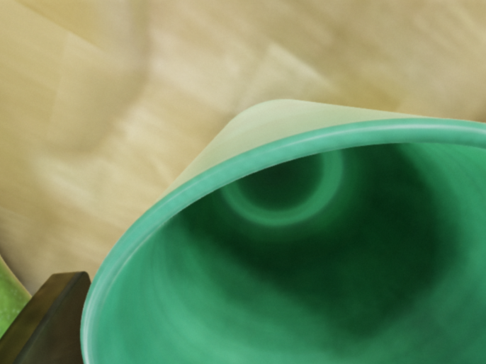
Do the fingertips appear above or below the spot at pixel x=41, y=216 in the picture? below
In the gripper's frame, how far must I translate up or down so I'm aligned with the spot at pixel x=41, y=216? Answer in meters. down: 0.012 meters
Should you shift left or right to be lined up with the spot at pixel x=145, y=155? left
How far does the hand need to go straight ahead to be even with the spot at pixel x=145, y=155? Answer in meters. 0.046 meters
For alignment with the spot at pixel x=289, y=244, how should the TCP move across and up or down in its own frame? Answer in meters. right: 0.012 meters, then down: 0.016 meters
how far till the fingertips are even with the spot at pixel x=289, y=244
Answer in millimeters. 32 millimeters
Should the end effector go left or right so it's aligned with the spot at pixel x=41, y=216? left
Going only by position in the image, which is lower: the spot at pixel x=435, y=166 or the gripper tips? the gripper tips
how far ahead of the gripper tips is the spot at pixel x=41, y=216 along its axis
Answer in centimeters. 4.7 centimeters
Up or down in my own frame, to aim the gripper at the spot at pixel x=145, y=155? up
